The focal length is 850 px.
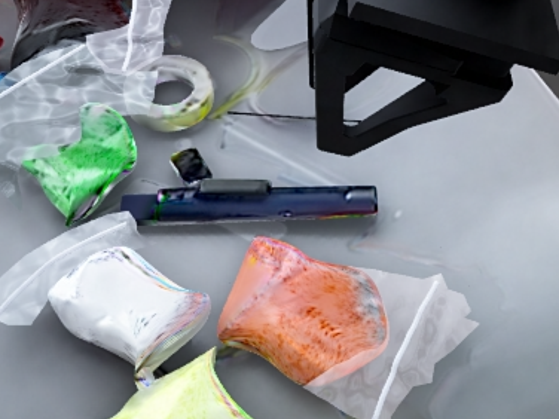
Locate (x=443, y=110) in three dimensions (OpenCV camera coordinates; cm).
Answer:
(5.6, -3.3, 28.4)

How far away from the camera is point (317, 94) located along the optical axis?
28.6 centimetres

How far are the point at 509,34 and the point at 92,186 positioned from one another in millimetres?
204

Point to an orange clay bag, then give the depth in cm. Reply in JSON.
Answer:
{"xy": [350, 364], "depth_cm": 32.5}

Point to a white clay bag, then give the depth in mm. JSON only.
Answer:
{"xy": [107, 291], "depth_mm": 330}

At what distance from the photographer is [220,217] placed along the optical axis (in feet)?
1.217

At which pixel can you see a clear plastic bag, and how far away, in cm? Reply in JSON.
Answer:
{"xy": [37, 100], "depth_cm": 40.1}

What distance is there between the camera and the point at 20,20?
16.91 inches

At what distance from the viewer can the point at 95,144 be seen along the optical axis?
0.380 meters

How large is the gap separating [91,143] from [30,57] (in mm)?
66

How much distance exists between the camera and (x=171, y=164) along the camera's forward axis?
0.392 meters

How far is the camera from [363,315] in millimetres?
335

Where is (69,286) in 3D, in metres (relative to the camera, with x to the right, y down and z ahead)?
(-0.079, 0.029, 0.338)

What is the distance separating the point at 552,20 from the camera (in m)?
0.243

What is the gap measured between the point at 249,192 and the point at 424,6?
16.3 centimetres

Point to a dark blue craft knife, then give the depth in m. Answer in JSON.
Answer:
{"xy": [332, 204], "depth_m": 0.369}

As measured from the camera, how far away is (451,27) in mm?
225
